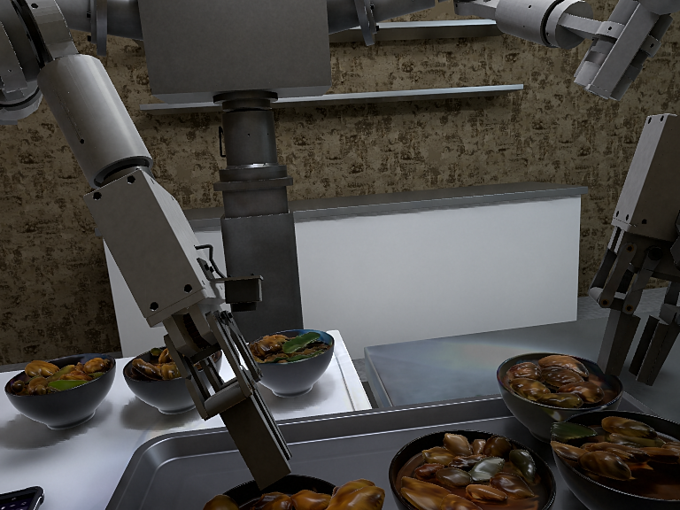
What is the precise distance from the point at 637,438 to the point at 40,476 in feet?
1.665

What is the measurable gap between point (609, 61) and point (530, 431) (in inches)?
18.30

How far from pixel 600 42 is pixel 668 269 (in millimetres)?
383

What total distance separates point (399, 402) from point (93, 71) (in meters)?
0.424

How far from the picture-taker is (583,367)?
46.3 centimetres

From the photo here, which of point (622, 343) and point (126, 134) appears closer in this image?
point (126, 134)

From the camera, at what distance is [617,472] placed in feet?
1.007

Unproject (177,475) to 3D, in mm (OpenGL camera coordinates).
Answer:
(-144, -196, -433)

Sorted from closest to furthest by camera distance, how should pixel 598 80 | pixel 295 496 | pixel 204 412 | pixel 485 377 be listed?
pixel 204 412
pixel 295 496
pixel 485 377
pixel 598 80

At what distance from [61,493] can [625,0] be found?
82.1 centimetres

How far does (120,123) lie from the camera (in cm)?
34.3

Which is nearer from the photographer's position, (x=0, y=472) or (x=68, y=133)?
(x=68, y=133)

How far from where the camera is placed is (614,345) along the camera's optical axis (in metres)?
0.421

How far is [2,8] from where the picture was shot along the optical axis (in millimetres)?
325

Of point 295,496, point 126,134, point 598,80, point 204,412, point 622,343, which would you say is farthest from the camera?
point 598,80

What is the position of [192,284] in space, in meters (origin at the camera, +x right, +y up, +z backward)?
(-0.092, -0.019, -0.306)

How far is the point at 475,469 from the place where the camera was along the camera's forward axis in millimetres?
345

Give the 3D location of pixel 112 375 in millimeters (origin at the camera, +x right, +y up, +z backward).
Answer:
(-254, -135, -546)

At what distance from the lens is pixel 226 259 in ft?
3.097

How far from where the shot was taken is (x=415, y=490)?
1.058 feet

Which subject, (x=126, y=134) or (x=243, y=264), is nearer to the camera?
(x=126, y=134)

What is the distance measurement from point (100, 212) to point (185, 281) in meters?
0.068

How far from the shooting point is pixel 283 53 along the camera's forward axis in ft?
2.861
